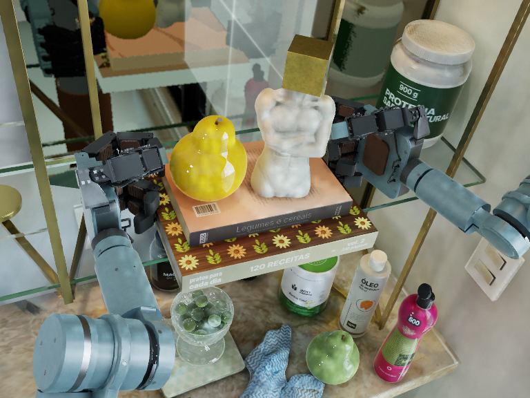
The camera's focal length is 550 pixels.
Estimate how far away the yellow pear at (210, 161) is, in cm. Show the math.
Real size: about 9.4 cm
Edge pixels: (180, 191), (235, 138)
Size in the image = sqrt((235 - 180)^2 + (191 - 138)^2) = 76 px
Depth = focal length * real size / size in the image = 550 * 9.4 / 76 = 68.0 cm
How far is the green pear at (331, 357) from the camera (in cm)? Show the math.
Real size: about 9.9 cm
Edge pixels: (306, 361), (359, 353)
Size in the image = sqrt((359 - 306)^2 + (361 - 353)^2) = 54 px
Depth = focal length * real size / size in the image = 550 * 9.9 / 54 = 100.8 cm
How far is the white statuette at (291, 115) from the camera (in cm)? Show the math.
Real size: about 9.3 cm
Edge pixels: (256, 114), (333, 118)
Size in the image = sqrt((333 - 256)^2 + (118 - 114)^2) = 77 px
Depth = focal length * real size / size in the image = 550 * 9.3 / 77 = 66.4 cm
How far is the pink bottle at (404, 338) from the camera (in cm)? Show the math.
Real size: about 5.5 cm
Edge pixels: (390, 331), (418, 346)
Size in the image = sqrt((418 - 390)^2 + (346 - 331)^2) = 32 px
Depth = focal length * real size / size in the image = 550 * 5.5 / 32 = 94.5 cm
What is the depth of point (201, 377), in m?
1.003
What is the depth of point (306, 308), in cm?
111.5
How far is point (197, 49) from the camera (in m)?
0.819
